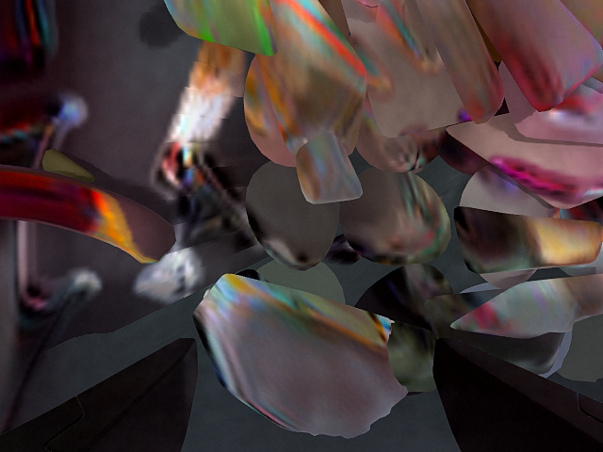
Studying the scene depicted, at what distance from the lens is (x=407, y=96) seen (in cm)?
9.8

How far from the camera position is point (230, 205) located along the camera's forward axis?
0.123m

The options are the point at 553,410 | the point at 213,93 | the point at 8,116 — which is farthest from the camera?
the point at 213,93

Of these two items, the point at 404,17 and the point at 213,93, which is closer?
the point at 404,17

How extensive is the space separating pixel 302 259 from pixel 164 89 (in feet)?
0.192

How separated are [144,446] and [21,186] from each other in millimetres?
50

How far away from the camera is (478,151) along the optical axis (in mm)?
110

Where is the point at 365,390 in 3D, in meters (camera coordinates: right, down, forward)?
(0.016, 0.040, 0.109)

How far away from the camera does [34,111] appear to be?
10.2 centimetres

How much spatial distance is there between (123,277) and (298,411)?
0.195ft

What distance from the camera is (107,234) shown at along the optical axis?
0.288 feet

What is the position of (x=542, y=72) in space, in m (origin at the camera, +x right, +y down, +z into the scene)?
(0.044, -0.028, 0.082)

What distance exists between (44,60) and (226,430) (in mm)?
103

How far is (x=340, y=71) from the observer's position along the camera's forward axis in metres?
0.097

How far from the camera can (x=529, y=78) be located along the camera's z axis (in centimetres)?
8.3

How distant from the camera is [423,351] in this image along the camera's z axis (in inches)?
4.41

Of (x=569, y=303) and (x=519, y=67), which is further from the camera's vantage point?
(x=569, y=303)
